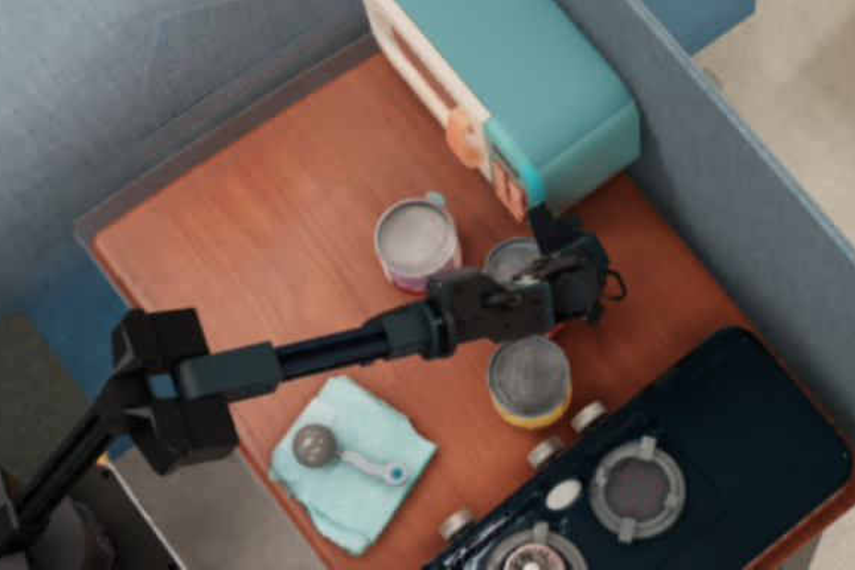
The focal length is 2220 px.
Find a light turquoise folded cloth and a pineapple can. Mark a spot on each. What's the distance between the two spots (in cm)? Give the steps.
Light turquoise folded cloth: pixel (382, 433), depth ≈ 175.2 cm
Pineapple can: pixel (536, 389), depth ≈ 171.3 cm
Gap across the image ≈ 12.7 cm
Depth gap = 175.2 - 171.3 = 3.9 cm
Total distance = √(gap across the image² + depth gap²) = √(12.7² + 3.9²) = 13.3 cm
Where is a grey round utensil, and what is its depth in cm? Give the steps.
Position in the image: (318, 447)
Edge pixels: (293, 440), (407, 469)
Apparent span = √((407 - 293)² + (469 - 440)²) = 118 px
Real span ≈ 9.2 cm
Depth = focal length · real span / apparent span = 2220 · 9.2 / 118 = 173.1 cm
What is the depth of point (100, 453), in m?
1.497
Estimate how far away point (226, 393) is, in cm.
146.7
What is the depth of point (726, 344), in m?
1.723
